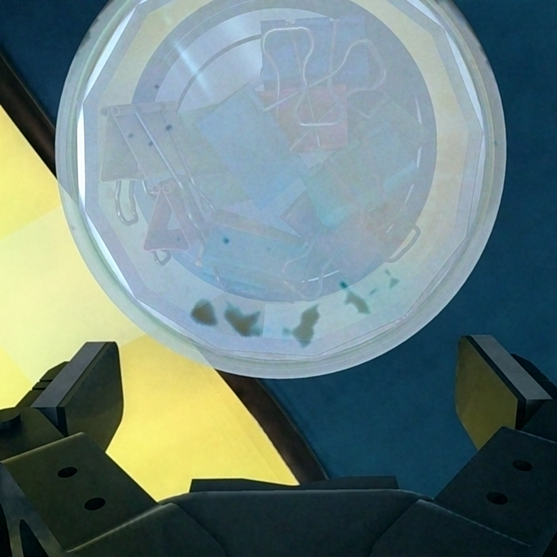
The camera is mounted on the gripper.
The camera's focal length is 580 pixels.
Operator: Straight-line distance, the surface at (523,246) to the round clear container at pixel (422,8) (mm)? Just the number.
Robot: 108
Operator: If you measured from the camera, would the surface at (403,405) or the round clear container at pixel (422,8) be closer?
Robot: round clear container at pixel (422,8)
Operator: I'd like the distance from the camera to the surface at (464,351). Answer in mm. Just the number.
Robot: 142
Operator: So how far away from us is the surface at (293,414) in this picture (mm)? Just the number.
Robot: 223
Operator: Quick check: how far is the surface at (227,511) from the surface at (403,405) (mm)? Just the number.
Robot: 153
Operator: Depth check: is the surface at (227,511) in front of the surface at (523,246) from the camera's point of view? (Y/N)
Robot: Y.
